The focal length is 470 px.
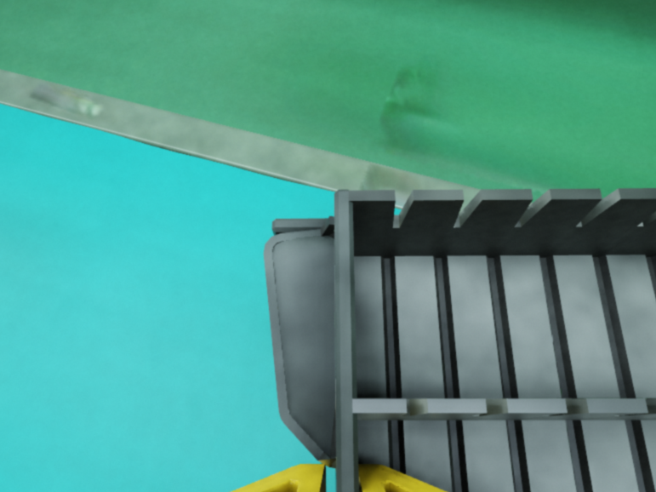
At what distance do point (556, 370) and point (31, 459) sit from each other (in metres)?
0.266

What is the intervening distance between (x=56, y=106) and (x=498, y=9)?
33.8 centimetres

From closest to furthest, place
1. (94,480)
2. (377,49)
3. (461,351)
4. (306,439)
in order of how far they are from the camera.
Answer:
1. (306,439)
2. (461,351)
3. (94,480)
4. (377,49)

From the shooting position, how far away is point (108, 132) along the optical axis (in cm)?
32.7

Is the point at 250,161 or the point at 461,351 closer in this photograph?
the point at 461,351

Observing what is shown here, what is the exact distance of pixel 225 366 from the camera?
10.33 inches

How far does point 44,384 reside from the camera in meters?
0.262

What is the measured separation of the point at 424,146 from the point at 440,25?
0.363 ft

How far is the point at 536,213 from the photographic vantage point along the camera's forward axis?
0.308 feet

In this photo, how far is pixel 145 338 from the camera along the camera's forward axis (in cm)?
27.0

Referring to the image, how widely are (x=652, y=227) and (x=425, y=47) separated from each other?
0.296 meters

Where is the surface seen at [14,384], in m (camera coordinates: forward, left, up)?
(0.262, 0.176, -0.078)

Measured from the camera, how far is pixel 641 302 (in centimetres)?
11.1

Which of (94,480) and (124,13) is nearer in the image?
(94,480)

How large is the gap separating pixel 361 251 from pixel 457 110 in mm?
257

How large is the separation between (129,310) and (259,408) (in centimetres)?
9.7

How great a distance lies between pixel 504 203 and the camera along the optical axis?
0.090 metres

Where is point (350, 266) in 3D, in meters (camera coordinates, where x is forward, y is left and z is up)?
(0.084, -0.004, -0.004)

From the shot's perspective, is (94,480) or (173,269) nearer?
(94,480)

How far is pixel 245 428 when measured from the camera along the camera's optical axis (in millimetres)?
250

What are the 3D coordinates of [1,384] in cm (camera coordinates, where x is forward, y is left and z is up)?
(26.2, 18.4, -7.8)

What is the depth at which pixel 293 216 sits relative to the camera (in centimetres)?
29.6

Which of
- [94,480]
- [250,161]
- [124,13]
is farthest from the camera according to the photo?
[124,13]
